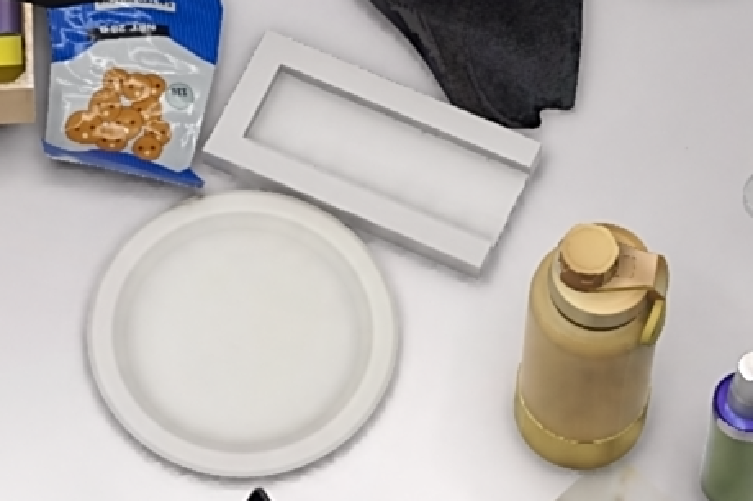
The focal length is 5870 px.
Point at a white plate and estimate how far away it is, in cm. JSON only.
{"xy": [190, 361], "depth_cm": 418.8}
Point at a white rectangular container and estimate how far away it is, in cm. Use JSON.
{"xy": [302, 138], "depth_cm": 426.1}
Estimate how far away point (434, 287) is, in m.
4.211
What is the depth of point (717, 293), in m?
4.200
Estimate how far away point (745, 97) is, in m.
4.275
